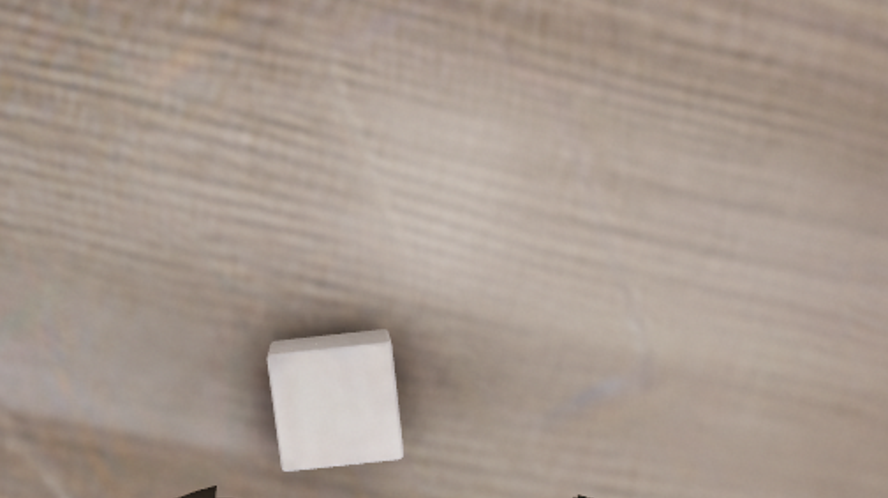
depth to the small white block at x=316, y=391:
229 mm
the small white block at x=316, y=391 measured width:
30 mm
